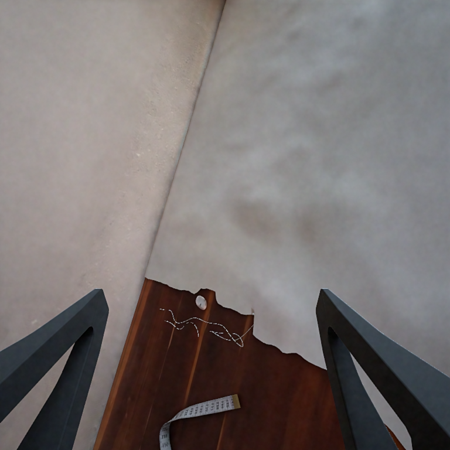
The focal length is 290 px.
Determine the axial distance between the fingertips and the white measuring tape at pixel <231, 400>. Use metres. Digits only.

0.12

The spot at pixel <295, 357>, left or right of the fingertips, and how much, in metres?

right 0.10

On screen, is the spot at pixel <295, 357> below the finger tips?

yes

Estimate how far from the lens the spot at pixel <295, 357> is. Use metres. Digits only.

0.37

